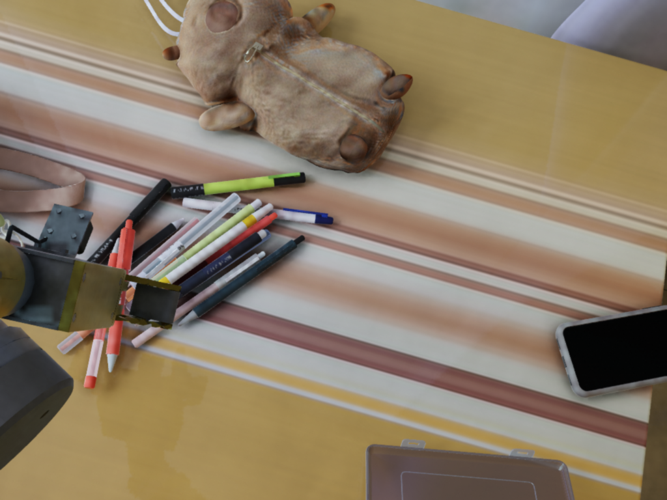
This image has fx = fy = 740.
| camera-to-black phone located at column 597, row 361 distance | 71.6cm |
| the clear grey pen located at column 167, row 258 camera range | 70.1cm |
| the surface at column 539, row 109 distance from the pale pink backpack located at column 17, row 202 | 56.3cm |
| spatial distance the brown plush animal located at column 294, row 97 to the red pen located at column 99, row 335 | 29.8cm |
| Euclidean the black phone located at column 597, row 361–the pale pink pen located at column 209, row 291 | 38.1cm |
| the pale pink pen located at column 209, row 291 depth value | 70.7cm |
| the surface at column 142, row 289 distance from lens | 53.9cm |
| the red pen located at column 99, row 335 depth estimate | 67.1cm |
